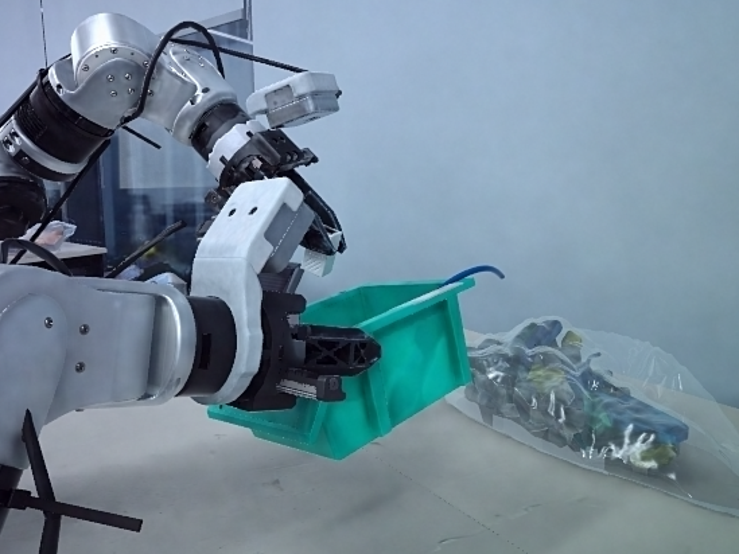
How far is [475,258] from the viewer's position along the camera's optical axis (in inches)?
49.14

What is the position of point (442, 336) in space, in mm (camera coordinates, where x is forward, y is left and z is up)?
(447, -52, -43)

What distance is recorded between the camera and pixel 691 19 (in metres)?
0.90

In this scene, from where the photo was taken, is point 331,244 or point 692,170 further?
point 692,170

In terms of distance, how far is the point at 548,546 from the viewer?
0.45m

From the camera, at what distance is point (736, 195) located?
886mm

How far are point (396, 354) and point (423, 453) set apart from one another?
22.1cm

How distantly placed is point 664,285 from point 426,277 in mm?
509

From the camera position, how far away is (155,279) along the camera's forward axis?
2.08 m

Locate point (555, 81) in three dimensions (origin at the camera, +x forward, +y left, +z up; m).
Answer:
(1.068, -0.323, 0.341)

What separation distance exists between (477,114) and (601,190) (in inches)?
11.71

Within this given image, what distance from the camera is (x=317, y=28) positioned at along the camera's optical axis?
1.53 m

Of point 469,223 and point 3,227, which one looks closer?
point 3,227

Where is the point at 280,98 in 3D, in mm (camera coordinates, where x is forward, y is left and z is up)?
(420, 62, 124)

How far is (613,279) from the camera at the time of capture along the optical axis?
103.8cm

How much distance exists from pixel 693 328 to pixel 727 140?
0.28 meters

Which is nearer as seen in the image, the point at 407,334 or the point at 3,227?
the point at 407,334

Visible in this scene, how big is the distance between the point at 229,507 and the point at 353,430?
18.1 cm

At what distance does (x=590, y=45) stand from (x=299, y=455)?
0.82 meters

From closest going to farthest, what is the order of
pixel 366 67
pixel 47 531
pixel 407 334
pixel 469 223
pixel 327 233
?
pixel 47 531, pixel 407 334, pixel 327 233, pixel 469 223, pixel 366 67

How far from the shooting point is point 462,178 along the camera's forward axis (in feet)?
4.09

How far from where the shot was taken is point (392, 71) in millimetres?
1355

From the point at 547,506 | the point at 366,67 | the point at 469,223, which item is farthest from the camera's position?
the point at 366,67
